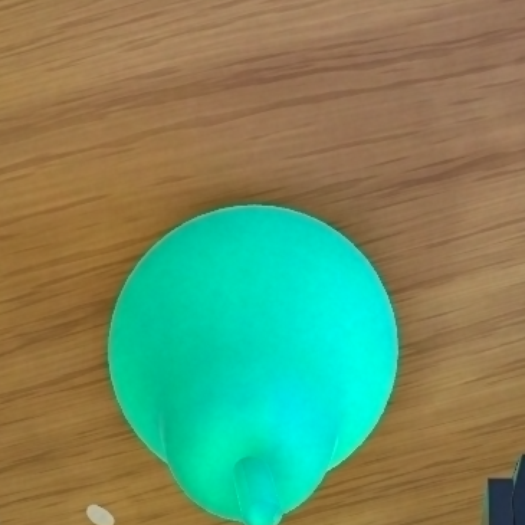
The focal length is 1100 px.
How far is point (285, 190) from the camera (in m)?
0.17
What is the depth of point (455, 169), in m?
0.17
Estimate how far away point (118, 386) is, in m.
0.15
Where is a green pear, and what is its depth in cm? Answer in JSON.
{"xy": [239, 384], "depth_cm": 13.0}
